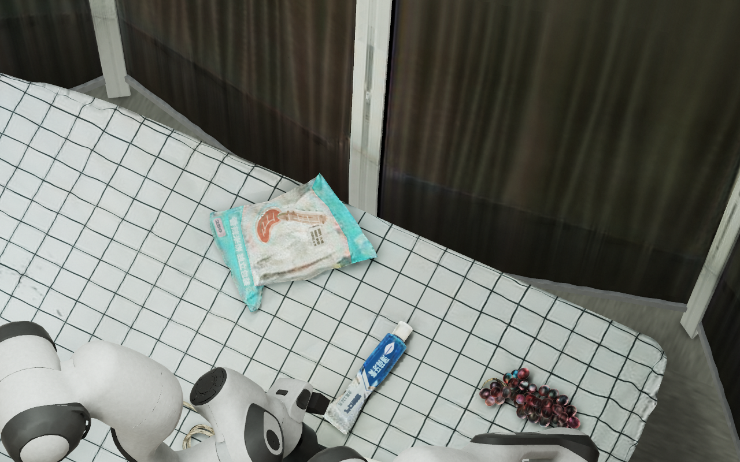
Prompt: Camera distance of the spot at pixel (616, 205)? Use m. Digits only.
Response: 4.77

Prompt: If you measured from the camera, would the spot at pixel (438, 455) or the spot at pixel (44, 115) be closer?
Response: spot at pixel (438, 455)

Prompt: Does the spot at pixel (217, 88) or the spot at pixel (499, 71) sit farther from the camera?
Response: spot at pixel (217, 88)

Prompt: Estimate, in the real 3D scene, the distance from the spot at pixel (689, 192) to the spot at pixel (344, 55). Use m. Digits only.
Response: 0.64

